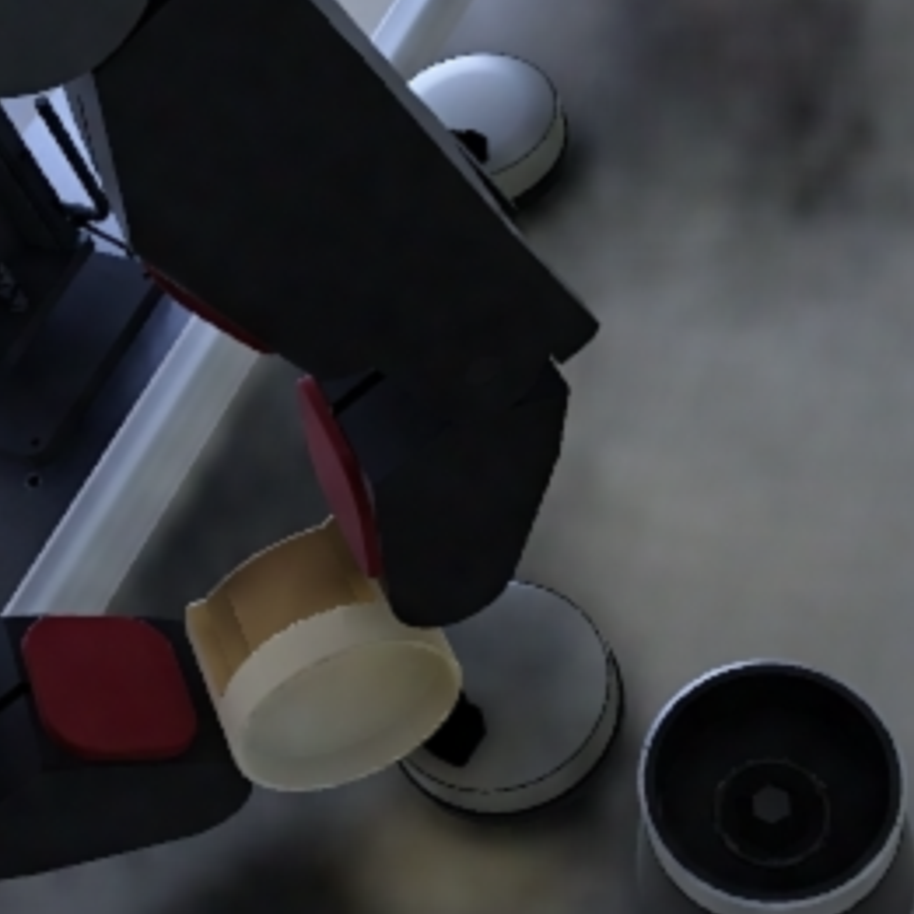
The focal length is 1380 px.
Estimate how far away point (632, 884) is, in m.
0.31
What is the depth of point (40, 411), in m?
0.92
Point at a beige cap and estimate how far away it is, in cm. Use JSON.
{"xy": [348, 695], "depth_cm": 27.5}
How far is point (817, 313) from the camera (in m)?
0.38
